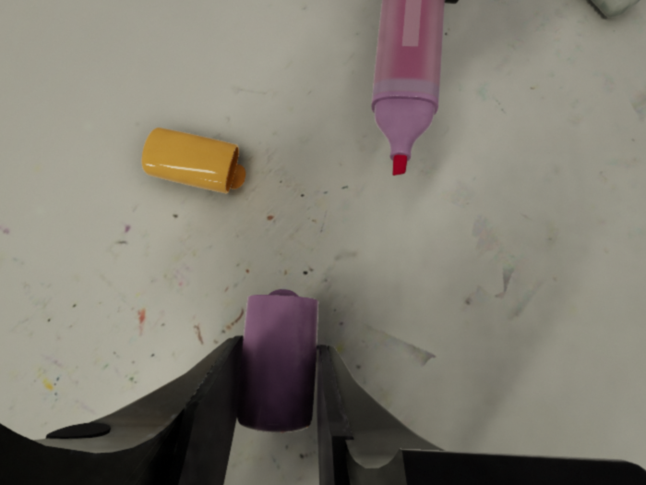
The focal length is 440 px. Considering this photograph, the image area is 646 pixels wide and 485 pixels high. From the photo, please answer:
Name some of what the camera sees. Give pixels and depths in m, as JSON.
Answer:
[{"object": "pink purple pen", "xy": [413, 32], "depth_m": 0.156}, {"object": "purple pen cap", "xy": [281, 326], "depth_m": 0.136}, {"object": "yellow orange pen cap", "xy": [202, 156], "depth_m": 0.199}]

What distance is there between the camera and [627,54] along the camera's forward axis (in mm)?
246

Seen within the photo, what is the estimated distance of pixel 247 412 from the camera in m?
0.129

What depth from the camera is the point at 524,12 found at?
9.83 inches

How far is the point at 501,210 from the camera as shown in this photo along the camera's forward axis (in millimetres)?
220

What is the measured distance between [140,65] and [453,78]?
6.53 inches

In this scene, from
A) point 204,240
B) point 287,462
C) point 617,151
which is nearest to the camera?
point 287,462

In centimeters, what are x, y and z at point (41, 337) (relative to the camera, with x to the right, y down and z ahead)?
(-12.6, 4.2, 19.4)

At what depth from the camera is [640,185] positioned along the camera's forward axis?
22.7 cm

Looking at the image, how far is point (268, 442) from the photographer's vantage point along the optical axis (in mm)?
189

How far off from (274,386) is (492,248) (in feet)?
0.444

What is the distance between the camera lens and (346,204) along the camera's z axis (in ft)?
0.711

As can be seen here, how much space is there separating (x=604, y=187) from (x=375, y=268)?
0.419 ft

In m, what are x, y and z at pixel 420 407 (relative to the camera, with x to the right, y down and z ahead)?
(0.044, 0.074, 0.195)

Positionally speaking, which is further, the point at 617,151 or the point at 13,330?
the point at 617,151

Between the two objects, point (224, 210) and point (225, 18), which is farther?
point (225, 18)

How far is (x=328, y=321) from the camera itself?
20.2 centimetres

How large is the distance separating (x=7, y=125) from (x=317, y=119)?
0.505 ft
